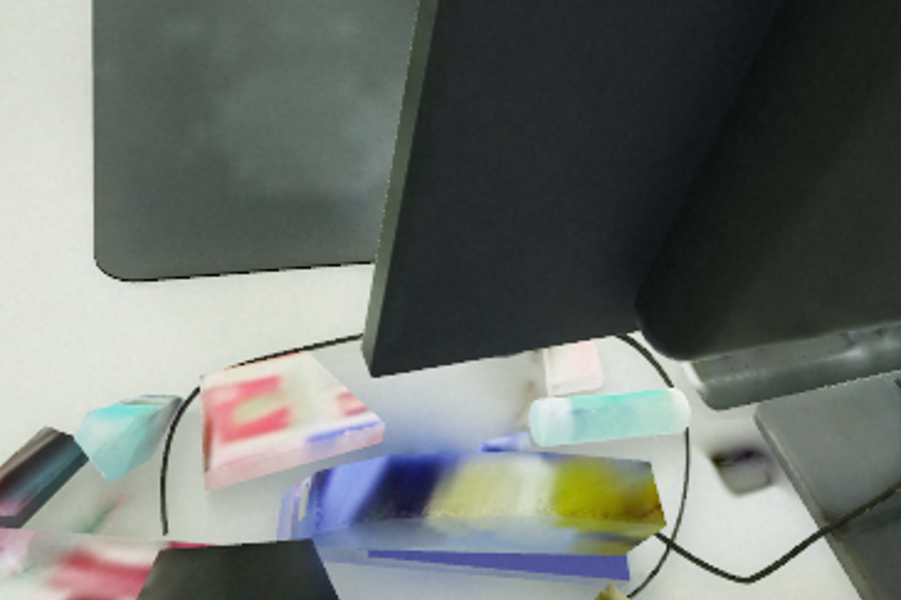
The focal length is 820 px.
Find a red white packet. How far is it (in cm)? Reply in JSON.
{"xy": [238, 401], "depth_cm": 33.7}
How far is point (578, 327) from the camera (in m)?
0.281
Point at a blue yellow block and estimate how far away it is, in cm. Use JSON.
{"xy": [504, 532], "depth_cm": 28.4}
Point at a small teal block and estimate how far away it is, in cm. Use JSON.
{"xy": [134, 443], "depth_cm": 31.1}
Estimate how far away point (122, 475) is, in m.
0.323
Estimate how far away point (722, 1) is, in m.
0.194
